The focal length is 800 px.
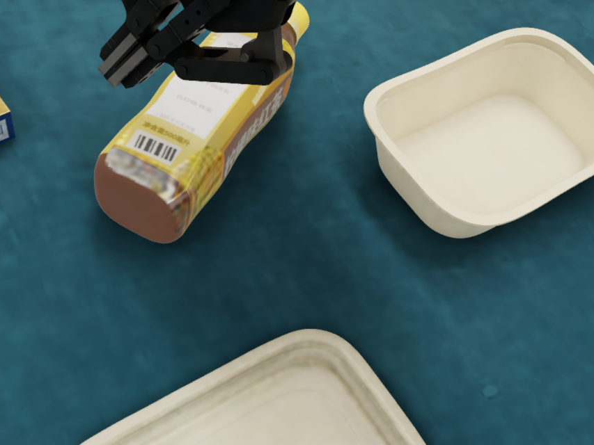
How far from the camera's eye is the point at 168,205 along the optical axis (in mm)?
455

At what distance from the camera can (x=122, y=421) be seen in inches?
16.76

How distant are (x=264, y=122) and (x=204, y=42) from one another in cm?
6.5

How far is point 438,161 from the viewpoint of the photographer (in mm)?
571

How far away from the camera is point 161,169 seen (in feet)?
1.489

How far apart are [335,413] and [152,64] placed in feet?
0.721

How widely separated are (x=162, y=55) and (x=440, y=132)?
0.237 metres

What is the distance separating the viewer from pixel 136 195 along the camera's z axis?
459 mm

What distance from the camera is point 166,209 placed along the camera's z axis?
458mm

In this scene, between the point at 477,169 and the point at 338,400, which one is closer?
the point at 338,400

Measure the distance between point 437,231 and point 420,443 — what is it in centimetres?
14.6

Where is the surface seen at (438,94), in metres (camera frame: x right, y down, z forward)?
(0.100, -0.091, 0.570)

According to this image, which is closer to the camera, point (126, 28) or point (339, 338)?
point (126, 28)

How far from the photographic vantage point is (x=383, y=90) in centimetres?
53.2

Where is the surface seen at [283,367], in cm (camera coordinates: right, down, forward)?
(-0.8, 8.4, 46.2)

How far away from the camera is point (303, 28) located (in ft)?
1.901

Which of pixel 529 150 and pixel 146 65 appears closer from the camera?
pixel 146 65

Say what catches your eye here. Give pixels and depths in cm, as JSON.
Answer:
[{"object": "cream food container", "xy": [443, 133], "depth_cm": 58.8}]
